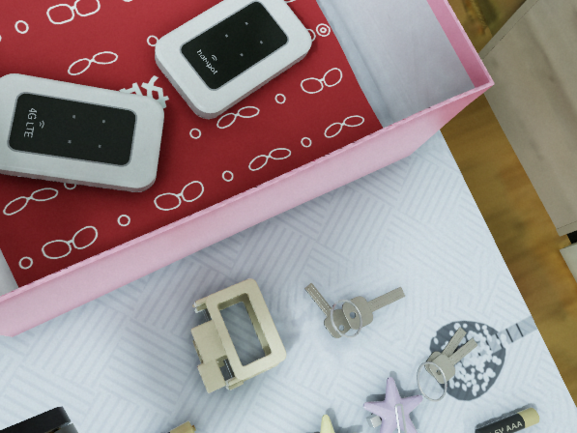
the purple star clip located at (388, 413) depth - 345 millimetres
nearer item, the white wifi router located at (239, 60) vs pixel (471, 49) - pixel (471, 49)
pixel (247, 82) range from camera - 354 millimetres
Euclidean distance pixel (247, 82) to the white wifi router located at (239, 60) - 15 millimetres
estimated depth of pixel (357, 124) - 380 millimetres
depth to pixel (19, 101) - 318 millimetres
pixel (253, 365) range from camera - 320 millimetres
